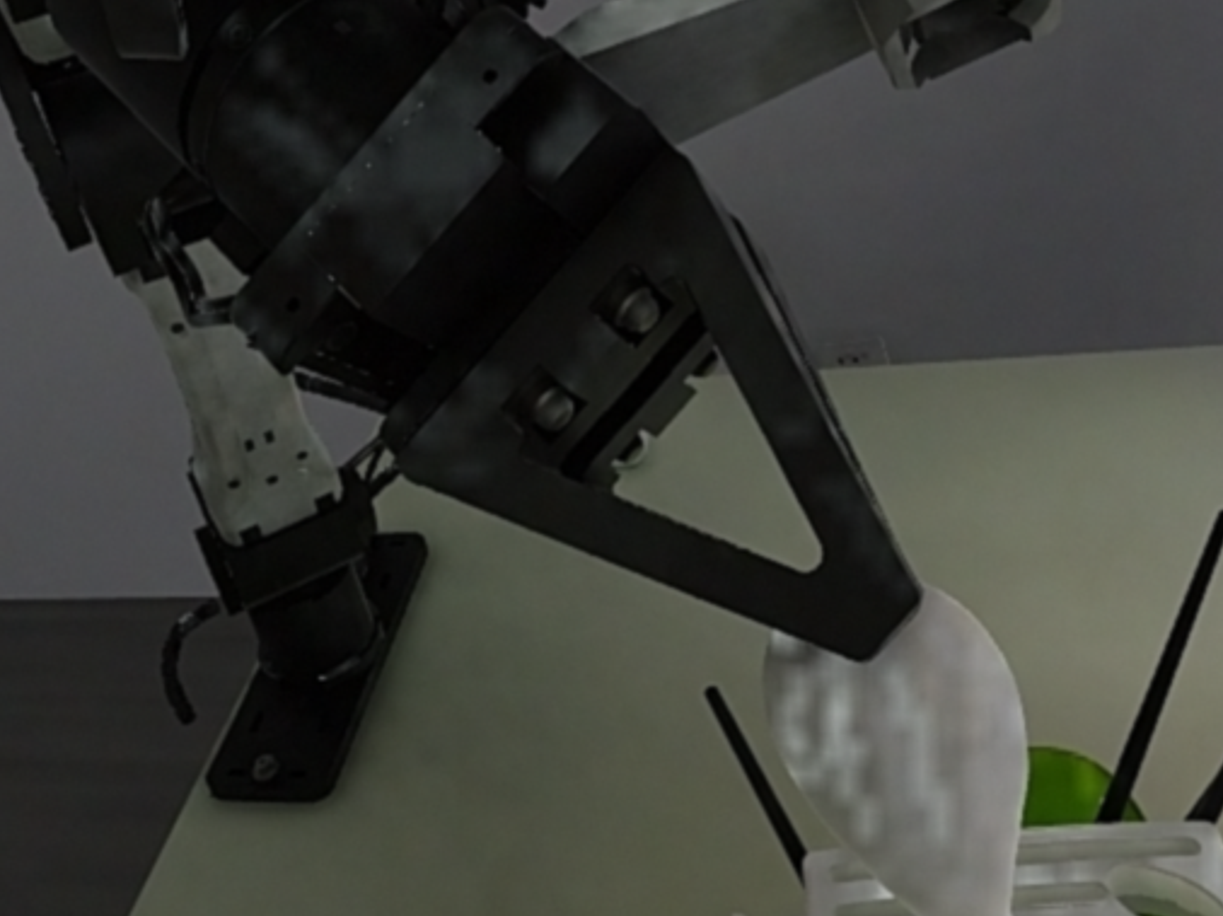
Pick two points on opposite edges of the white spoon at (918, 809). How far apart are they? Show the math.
Actual size ≈ 3.3 cm
Endpoints: (836, 838), (1026, 771)
Size in pixels = √((1026 - 836)² + (838 - 771)²) = 201 px
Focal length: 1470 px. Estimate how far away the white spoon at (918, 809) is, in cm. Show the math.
Depth = focal length · actual size / size in pixels = 1470 · 3.3 / 201 = 24.1 cm
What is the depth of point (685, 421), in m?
0.979
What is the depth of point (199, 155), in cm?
27.4
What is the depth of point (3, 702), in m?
1.961
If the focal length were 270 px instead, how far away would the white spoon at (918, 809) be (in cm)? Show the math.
Depth = focal length · actual size / size in pixels = 270 · 3.3 / 201 = 4.4 cm
